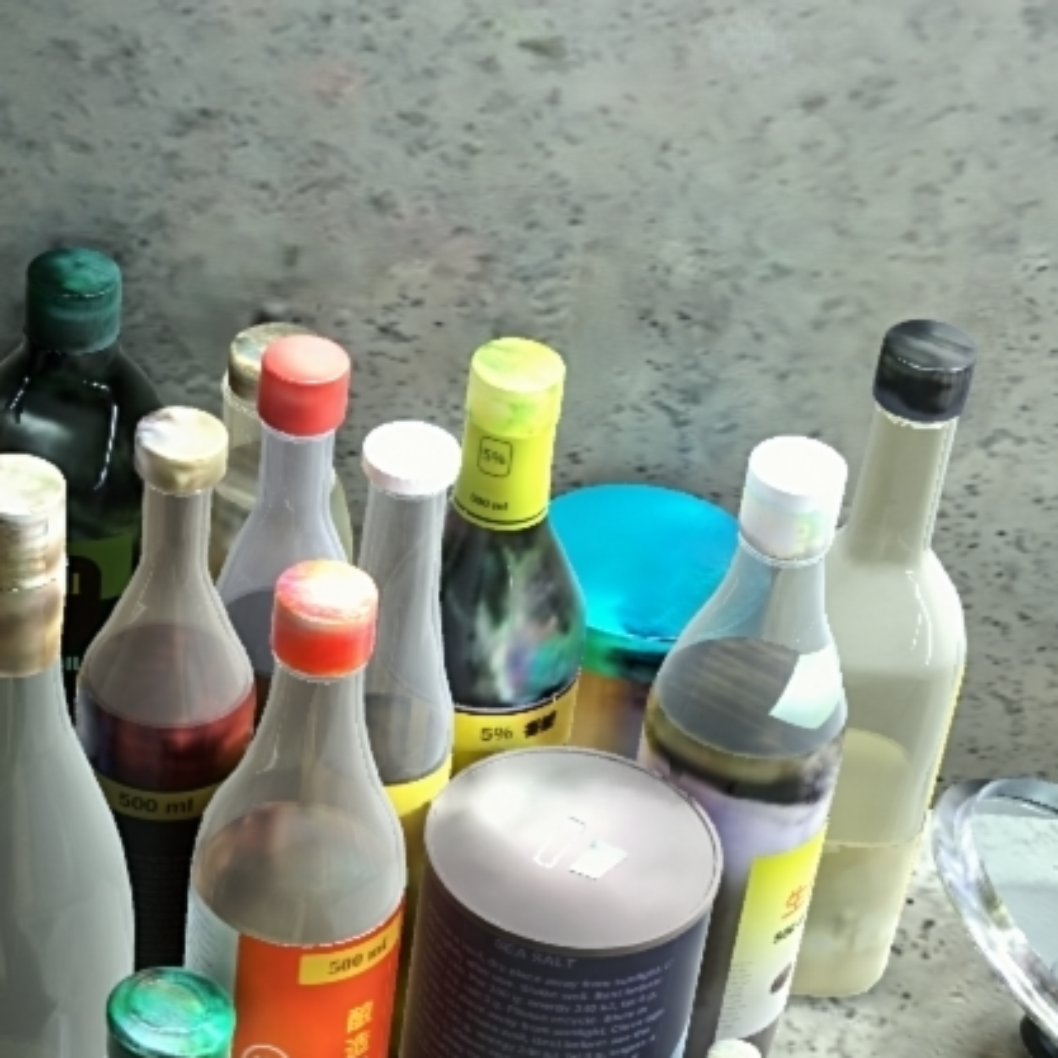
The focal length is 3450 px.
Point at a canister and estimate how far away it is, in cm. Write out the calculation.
Pixel: (605, 848)
Opposite edges: (411, 956), (689, 1014)
Apparent size = sqrt((689 - 411)**2 + (1014 - 956)**2) = 284 px
Actual size ~ 9.3 cm
Distance from the camera = focal length * actual size / apparent size = 3450 * 9.3 / 284 = 113.0 cm
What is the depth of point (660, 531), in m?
1.230
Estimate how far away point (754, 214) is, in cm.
118.1
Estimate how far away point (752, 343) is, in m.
1.216
